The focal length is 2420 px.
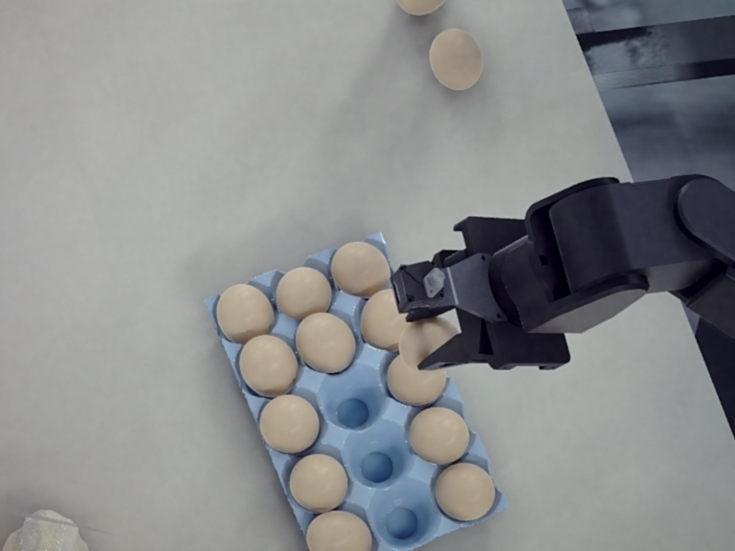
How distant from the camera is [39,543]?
5.607ft

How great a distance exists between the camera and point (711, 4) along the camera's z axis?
2.811 meters

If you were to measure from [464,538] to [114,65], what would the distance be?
476 mm

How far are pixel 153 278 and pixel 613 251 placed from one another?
1.529ft

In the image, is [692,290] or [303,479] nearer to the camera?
[692,290]

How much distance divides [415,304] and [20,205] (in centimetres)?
46.8

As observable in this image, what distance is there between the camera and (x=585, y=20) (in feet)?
8.922

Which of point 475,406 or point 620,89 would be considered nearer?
point 475,406

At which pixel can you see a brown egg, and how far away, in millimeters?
(315, 289), 1766 millimeters

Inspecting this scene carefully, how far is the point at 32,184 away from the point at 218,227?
0.150m

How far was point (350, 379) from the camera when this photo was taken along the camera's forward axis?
1.768 m

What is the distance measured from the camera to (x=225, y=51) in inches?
75.21

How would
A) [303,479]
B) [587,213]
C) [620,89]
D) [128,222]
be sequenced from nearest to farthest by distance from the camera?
[587,213]
[303,479]
[128,222]
[620,89]

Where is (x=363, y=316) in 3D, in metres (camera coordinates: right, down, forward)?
(-0.003, 0.030, 1.770)

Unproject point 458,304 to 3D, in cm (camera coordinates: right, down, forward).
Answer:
(5.8, 1.8, 152.6)

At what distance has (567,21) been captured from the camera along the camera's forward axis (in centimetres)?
191.6

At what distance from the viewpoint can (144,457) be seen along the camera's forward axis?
5.811 feet

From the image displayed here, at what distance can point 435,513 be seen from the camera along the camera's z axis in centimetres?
172.1
